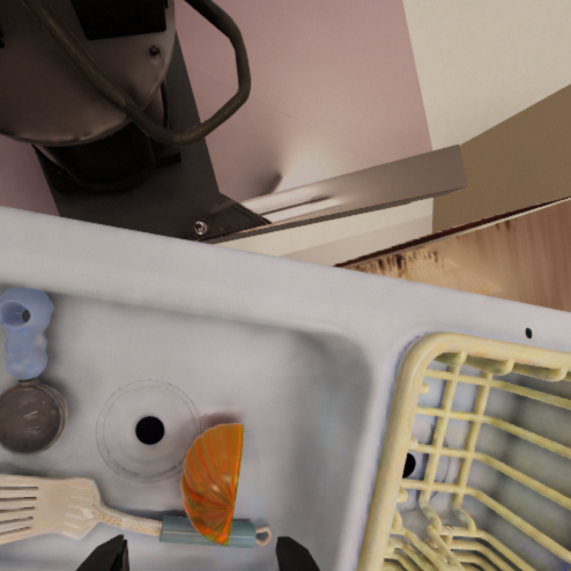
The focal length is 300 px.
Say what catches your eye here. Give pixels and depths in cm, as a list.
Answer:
- grey scoop (15,427): 13.0 cm
- slotted spatula (52,513): 13.8 cm
- orange pumpkin like toy (214,466): 13.4 cm

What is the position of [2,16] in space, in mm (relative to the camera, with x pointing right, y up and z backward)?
(-110, 102, -106)

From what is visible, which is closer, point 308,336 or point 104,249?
point 104,249

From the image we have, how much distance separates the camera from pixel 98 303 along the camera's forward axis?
0.153 meters

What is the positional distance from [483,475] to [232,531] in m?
0.176

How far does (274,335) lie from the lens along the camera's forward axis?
7.39 inches

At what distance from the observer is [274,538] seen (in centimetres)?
17.9

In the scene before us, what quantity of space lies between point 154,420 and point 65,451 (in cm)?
5.5

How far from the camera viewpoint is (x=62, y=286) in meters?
0.104

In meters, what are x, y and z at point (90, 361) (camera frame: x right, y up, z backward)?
(-0.118, -0.046, -0.152)

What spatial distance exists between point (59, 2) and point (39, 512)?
0.250m

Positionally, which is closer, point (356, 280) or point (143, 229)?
point (356, 280)

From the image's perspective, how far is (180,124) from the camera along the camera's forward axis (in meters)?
0.218

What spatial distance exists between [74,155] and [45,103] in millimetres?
38

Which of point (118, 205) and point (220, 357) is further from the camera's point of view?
point (118, 205)

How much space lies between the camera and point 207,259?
119 mm

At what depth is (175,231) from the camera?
0.214m

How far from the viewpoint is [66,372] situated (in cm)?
14.8
